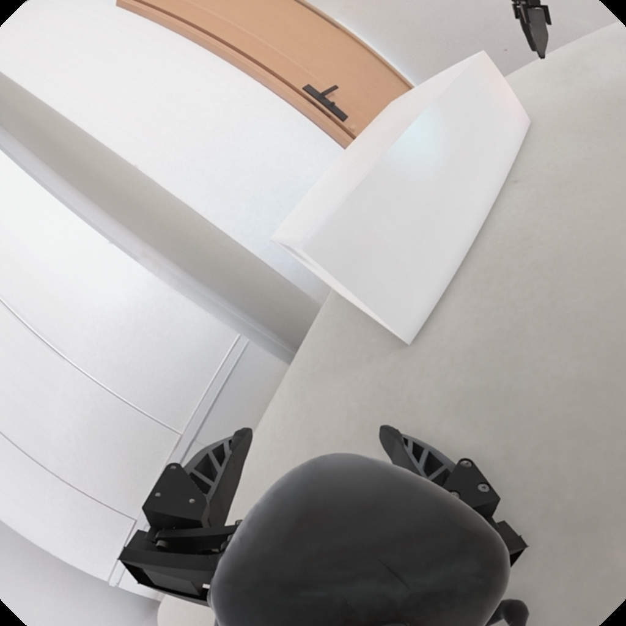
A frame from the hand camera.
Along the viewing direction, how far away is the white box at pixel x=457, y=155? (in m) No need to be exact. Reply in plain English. That's 0.22 metres.
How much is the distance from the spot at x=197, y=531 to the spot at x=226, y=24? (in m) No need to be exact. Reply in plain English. The distance is about 1.50 metres.
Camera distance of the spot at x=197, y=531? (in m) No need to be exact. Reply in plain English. It's 0.07 metres away.
